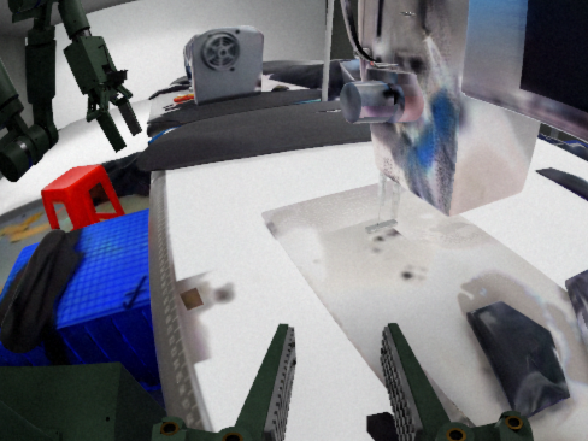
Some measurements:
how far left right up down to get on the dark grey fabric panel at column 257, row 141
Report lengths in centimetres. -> left by 11.8 cm / up by 12.9 cm
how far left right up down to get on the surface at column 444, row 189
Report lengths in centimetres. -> right by 5.9 cm / up by 7.5 cm
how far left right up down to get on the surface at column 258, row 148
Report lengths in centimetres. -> left by 10.9 cm / up by 11.5 cm
